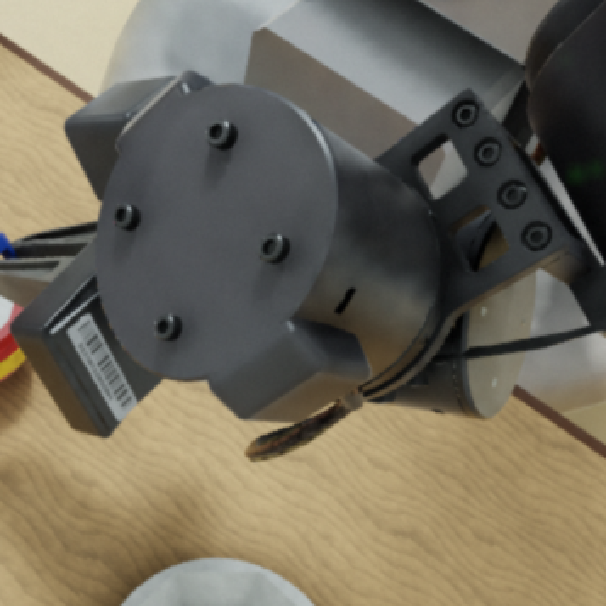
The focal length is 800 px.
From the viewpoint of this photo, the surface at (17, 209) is 0.470 m away.
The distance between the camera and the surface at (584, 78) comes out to 0.191 m.
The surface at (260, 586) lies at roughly 0.342 m from the camera.
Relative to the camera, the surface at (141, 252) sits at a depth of 0.159 m.
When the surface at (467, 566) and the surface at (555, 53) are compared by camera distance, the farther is the surface at (467, 566).
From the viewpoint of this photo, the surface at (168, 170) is 0.158 m away.
